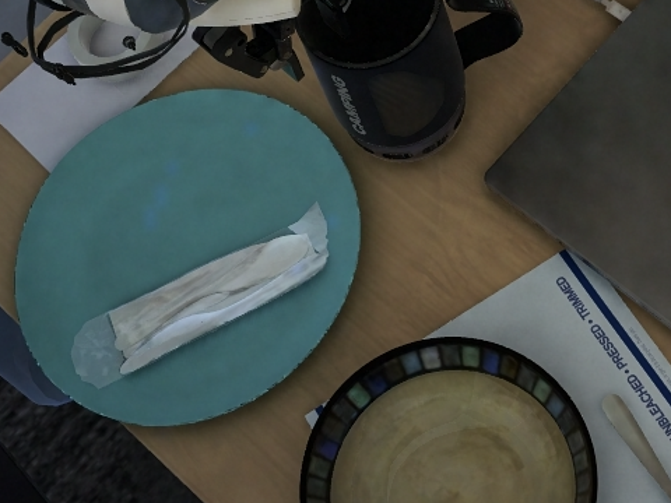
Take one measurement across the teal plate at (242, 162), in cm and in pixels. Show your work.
Physical size ~ 27.5 cm
Edges: (56, 386), (316, 125)
Apparent size = sqrt((316 - 56)**2 + (386 - 125)**2) = 368 px
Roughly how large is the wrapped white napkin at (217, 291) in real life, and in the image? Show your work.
Physical size ~ 21.1 cm
Edges: (74, 367), (327, 234)
Apparent size = sqrt((327 - 74)**2 + (367 - 234)**2) = 286 px
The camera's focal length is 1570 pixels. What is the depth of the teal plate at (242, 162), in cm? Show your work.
Depth = focal length * physical size / apparent size = 1570 * 27.5 / 368 = 117.3 cm
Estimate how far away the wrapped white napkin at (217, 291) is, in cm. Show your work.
Depth = focal length * physical size / apparent size = 1570 * 21.1 / 286 = 115.8 cm
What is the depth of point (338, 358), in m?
1.155
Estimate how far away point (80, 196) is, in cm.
122.9
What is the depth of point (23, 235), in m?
1.211
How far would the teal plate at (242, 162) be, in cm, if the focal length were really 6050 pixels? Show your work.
Depth = focal length * physical size / apparent size = 6050 * 27.5 / 368 = 452.1 cm
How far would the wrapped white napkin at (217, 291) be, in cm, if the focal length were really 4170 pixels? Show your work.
Depth = focal length * physical size / apparent size = 4170 * 21.1 / 286 = 307.6 cm
